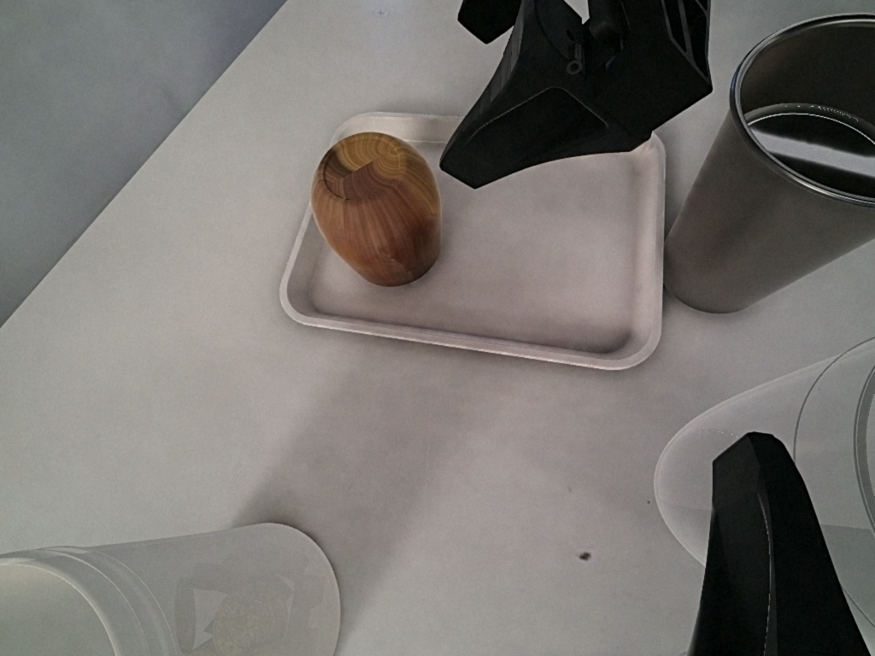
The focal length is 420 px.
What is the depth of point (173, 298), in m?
0.31
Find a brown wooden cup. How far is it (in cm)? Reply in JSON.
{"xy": [355, 210], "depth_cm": 21.7}
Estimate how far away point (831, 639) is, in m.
0.07
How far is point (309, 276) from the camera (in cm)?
29.5
